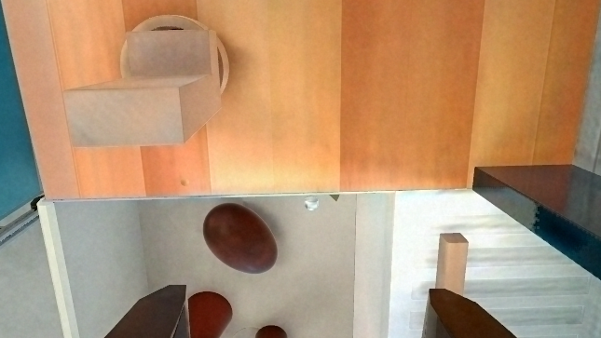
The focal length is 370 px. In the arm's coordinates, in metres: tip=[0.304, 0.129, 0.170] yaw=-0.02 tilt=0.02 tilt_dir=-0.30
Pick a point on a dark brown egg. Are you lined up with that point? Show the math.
Dark brown egg: at (247, 242)
Where the gripper would land: (296, 194)
Offset right in the image ≈ -0.031 m
Offset up in the image ≈ -0.056 m
Image right, in the arm's axes = (cos(yaw), sin(yaw)) = (cos(-0.02), sin(-0.02)) = (1.000, -0.020)
Image up, in the arm's axes = (-sin(yaw), cos(yaw)) = (0.020, 1.000)
Move = offset right × image right + offset up × image up = -0.031 × (1.000, -0.020) + (-0.056) × (0.020, 1.000) = (-0.032, -0.055) m
Goal = tip + move = (0.304, 0.129) + (-0.032, -0.055) = (0.272, 0.074) m
Distance to move = √((-0.032)² + (-0.055)²) = 0.064 m
Lined up (within 0.02 m)? 0.064 ≥ 0.02, so no
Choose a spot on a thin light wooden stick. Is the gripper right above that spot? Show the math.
Thin light wooden stick: at (444, 279)
Where the gripper would land: (296, 194)
Offset right in the image ≈ 0.070 m
Offset up in the image ≈ -0.040 m
Image right, in the arm's axes = (cos(yaw), sin(yaw)) = (cos(-0.02), sin(-0.02)) = (1.000, -0.020)
Image up, in the arm's axes = (-sin(yaw), cos(yaw)) = (0.020, 1.000)
Move = offset right × image right + offset up × image up = 0.070 × (1.000, -0.020) + (-0.040) × (0.020, 1.000) = (0.069, -0.041) m
Goal = tip + move = (0.304, 0.129) + (0.069, -0.041) = (0.373, 0.088) m
Distance to move = √(0.069² + (-0.041)²) = 0.080 m
Lined up (within 0.02 m)? 0.080 ≥ 0.02, so no
